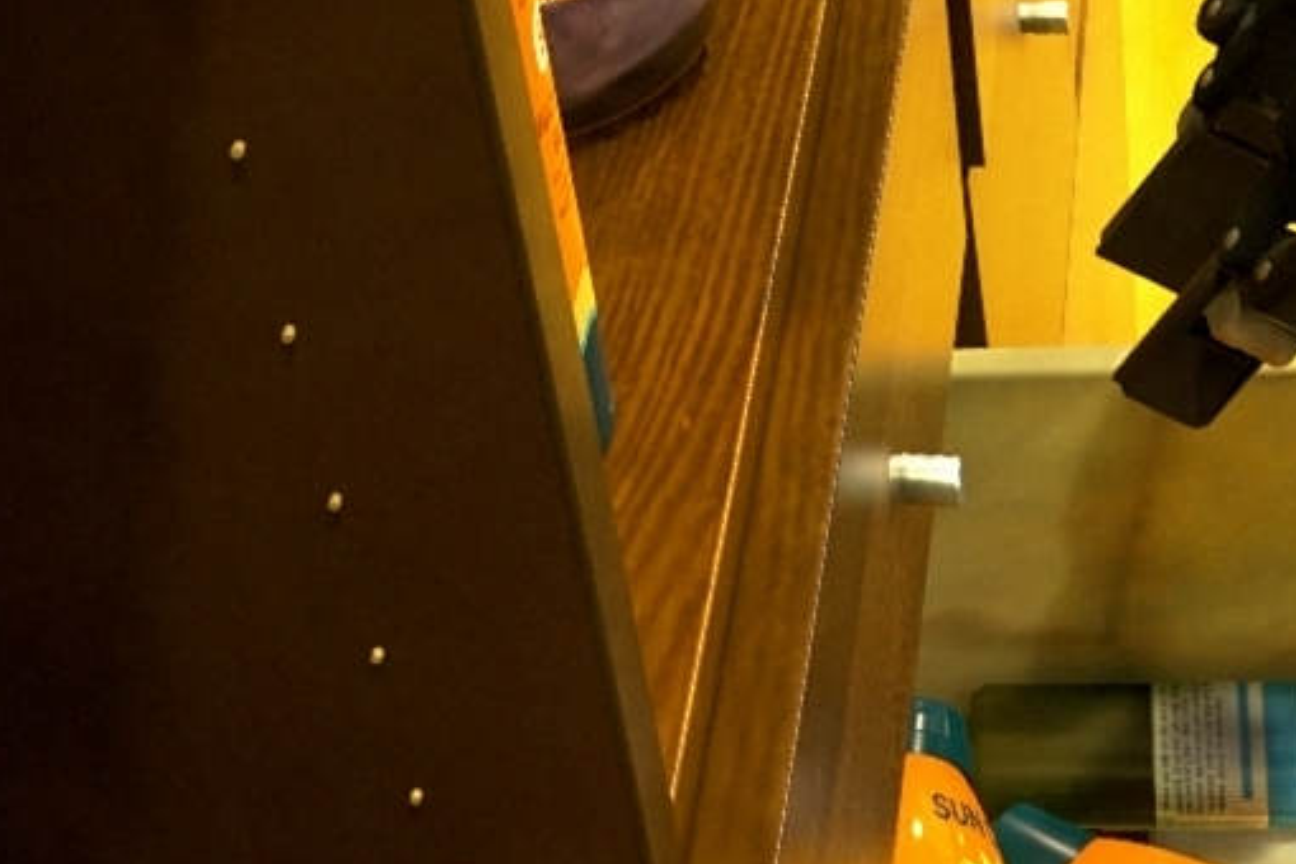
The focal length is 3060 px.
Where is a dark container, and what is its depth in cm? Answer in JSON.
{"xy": [1099, 771], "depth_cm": 87.9}
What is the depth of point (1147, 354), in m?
0.611
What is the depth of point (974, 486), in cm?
86.7
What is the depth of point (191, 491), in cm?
45.9
